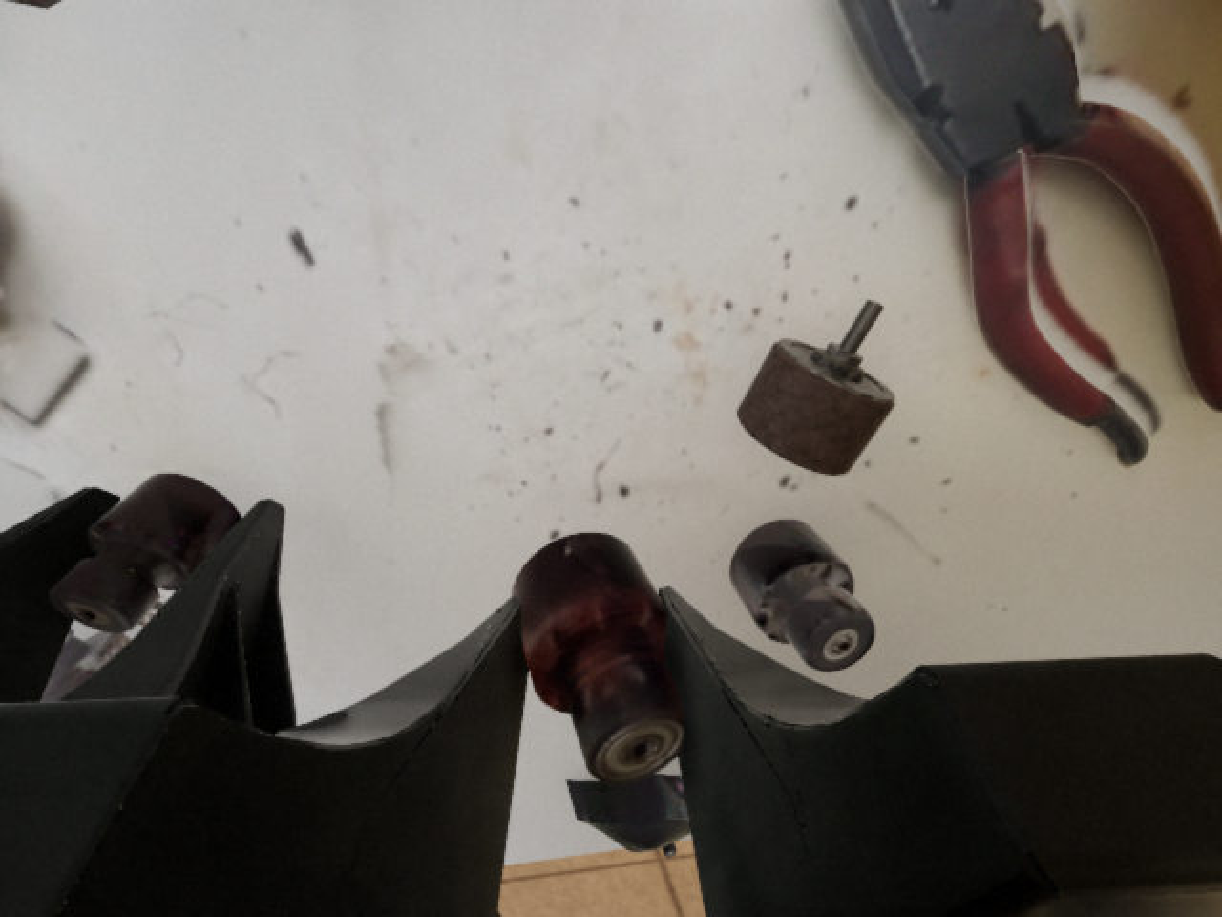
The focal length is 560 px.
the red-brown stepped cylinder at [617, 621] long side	2 in.
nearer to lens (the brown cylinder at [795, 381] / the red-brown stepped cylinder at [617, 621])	The red-brown stepped cylinder.
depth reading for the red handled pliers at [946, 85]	5 in.
